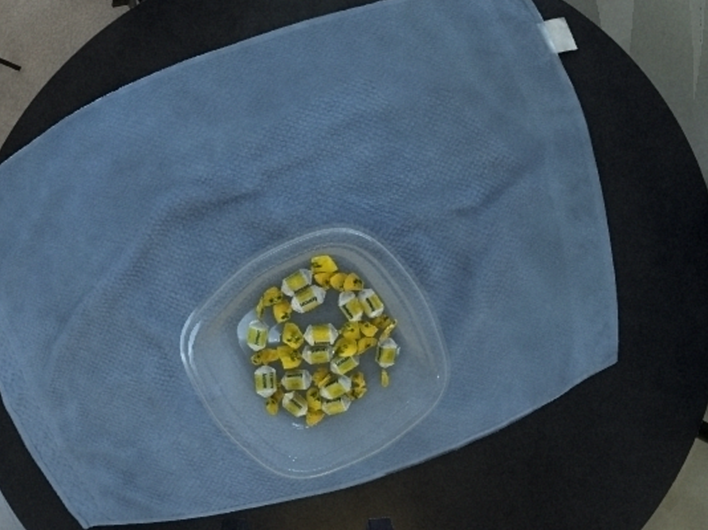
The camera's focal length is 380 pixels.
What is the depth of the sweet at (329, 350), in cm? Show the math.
Real span ≈ 6.2 cm
Edge pixels: (279, 358), (357, 347)
Span in the image = √((357 - 279)² + (358 - 347)²) = 79 px
Distance = focal length · real span / span in the image = 380 · 6.2 / 79 = 29.8 cm
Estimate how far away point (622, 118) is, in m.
0.289
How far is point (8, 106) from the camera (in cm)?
98.0
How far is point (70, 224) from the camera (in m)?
0.291
